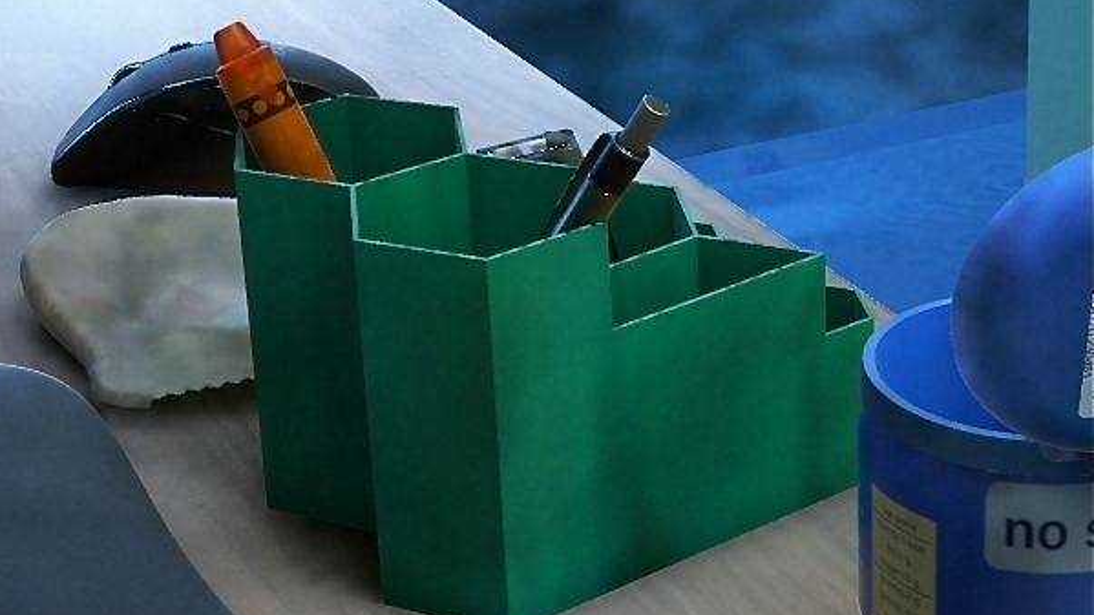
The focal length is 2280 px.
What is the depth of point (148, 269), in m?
0.635
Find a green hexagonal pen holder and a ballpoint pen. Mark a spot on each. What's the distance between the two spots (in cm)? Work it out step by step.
Green hexagonal pen holder: pixel (704, 373), depth ≈ 48.9 cm
Ballpoint pen: pixel (581, 199), depth ≈ 46.3 cm
Difference in the image plane ≈ 4.9 cm
Depth difference = 48.9 − 46.3 = 2.6 cm
Total distance = √(difference in the image plane² + depth difference²) = √(4.9² + 2.6²) = 5.5 cm
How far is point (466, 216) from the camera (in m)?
0.511
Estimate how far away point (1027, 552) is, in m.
0.363
